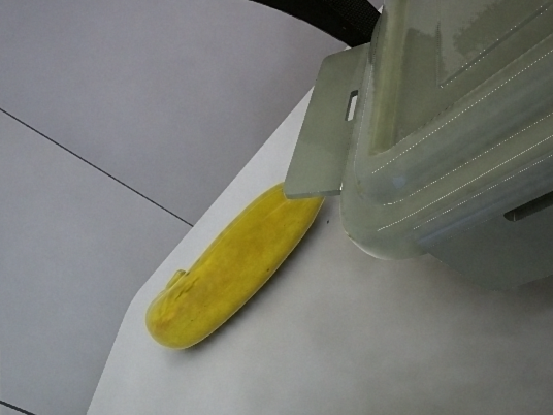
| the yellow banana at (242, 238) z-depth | 25.5 centimeters |
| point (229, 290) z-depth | 26.6 centimeters |
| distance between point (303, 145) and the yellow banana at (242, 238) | 11.4 centimeters |
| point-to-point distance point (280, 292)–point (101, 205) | 52.5 centimeters |
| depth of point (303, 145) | 15.1 centimeters |
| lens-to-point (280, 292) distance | 25.6 centimeters |
